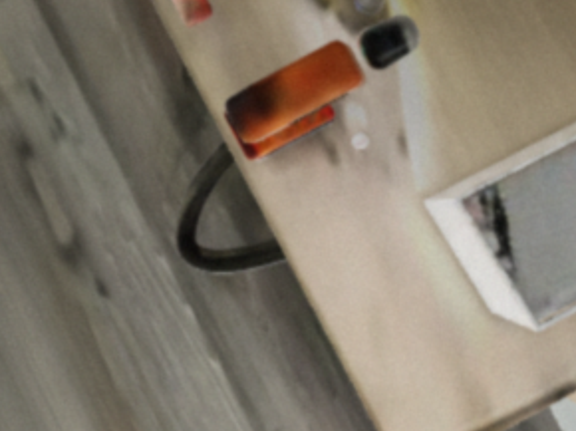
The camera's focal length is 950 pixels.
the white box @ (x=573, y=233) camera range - 95.2 cm
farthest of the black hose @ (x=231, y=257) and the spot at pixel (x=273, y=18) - The black hose @ (x=231, y=257)
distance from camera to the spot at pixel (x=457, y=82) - 113.9 cm
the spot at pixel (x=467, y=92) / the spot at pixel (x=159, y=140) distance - 103.8 cm
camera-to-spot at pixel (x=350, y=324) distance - 113.6 cm
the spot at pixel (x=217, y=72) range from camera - 113.2 cm
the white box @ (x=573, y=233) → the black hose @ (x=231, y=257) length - 104.1 cm
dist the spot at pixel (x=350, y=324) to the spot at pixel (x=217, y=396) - 98.0 cm
